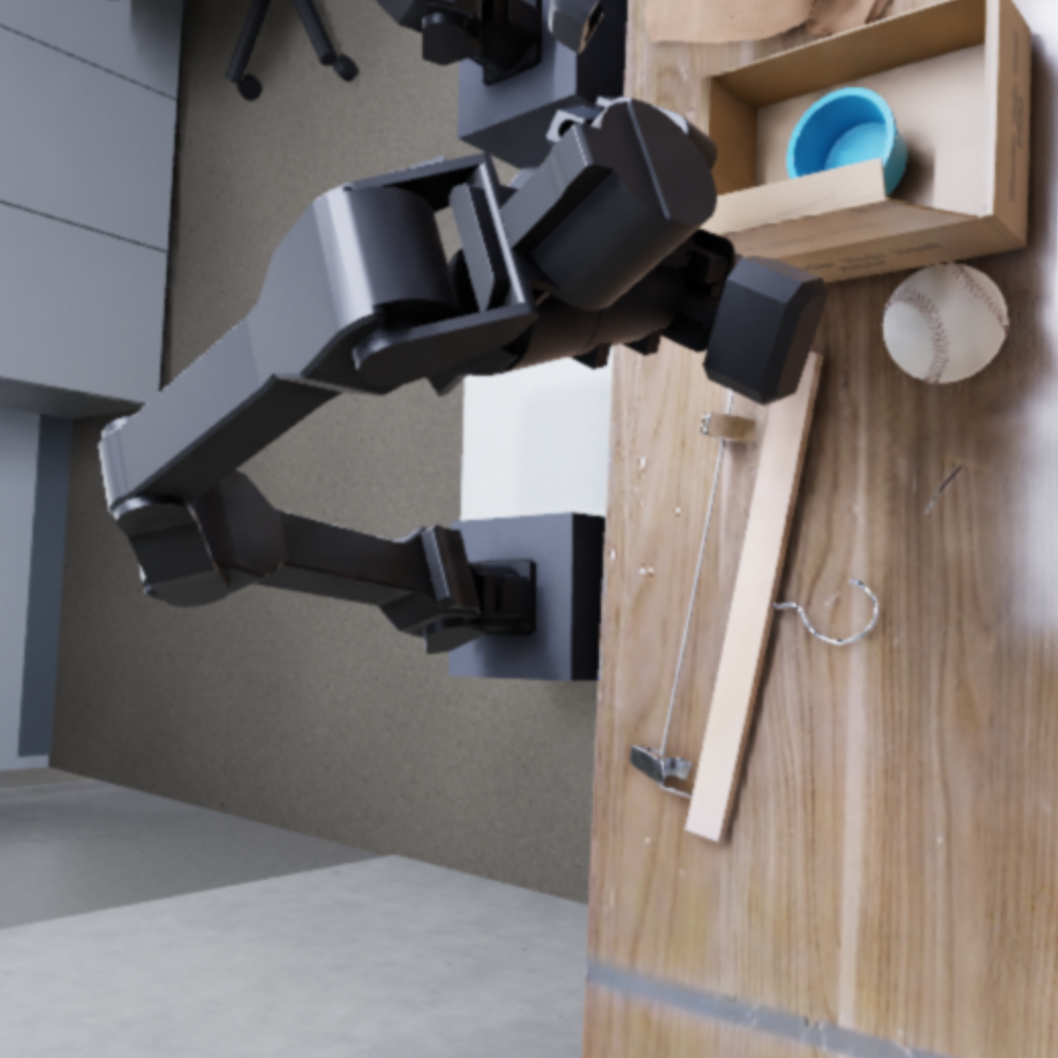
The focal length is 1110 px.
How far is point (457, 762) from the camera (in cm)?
215.7
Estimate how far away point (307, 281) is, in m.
0.44
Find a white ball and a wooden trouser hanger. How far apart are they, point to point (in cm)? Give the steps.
White ball: pixel (933, 340), depth ≈ 66.7 cm
Wooden trouser hanger: pixel (752, 638), depth ≈ 79.0 cm
Difference in the image plane ≈ 20.7 cm
Depth difference = 79.0 − 66.7 = 12.3 cm
Total distance = √(difference in the image plane² + depth difference²) = √(20.7² + 12.3²) = 24.1 cm
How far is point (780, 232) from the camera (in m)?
0.62
